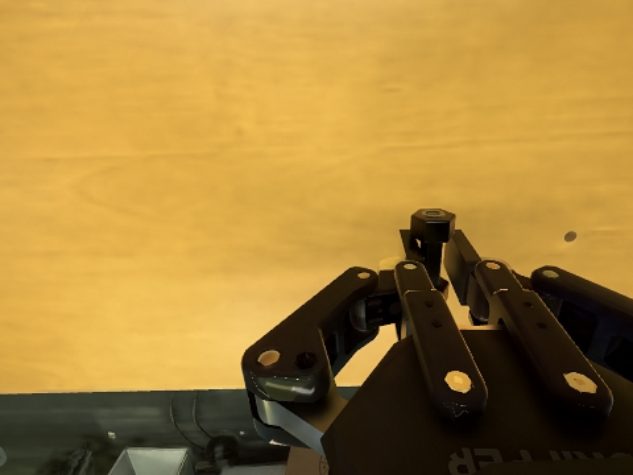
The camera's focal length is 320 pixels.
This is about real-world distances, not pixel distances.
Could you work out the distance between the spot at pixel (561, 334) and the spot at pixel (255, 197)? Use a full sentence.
Going straight from the spot at pixel (561, 334) to the spot at pixel (255, 197) covers 199 millimeters.
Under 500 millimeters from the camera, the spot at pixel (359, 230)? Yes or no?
Yes.
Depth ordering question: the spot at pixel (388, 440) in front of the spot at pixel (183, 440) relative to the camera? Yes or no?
Yes.
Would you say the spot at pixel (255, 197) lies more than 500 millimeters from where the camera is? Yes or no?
No.
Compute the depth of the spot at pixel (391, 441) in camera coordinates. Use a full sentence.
The distance from the camera to the spot at pixel (391, 441) is 64 millimeters.
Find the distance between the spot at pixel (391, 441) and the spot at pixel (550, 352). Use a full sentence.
Between the spot at pixel (391, 441) and the spot at pixel (550, 352), the distance is 43 millimeters.
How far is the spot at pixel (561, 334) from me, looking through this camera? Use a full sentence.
The range from the camera to the spot at pixel (561, 334) is 76 millimeters.
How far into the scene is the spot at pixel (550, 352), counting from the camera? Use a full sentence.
The camera sees the spot at pixel (550, 352) at a depth of 72 millimeters.
